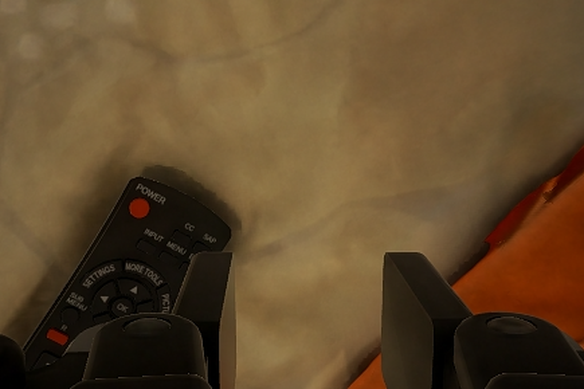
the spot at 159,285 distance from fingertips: 20 centimeters
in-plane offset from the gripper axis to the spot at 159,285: left by 5 centimeters / down by 5 centimeters
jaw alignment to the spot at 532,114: right by 11 centimeters / up by 2 centimeters
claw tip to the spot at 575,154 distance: 25 centimeters
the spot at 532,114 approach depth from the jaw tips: 21 centimeters
